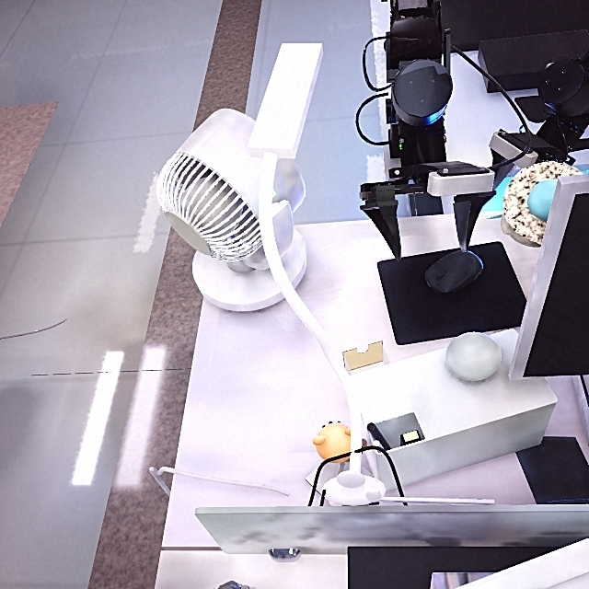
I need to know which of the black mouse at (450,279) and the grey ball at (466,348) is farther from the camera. The black mouse
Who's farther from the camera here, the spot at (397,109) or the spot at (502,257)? The spot at (502,257)
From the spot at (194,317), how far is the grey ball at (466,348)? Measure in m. 1.378 metres
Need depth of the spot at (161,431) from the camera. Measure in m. 1.778 metres
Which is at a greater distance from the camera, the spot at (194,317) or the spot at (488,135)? The spot at (194,317)
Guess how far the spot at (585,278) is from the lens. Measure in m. 0.554 metres
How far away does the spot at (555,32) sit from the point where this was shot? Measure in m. 1.395 metres
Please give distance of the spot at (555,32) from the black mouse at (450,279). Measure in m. 0.775 metres
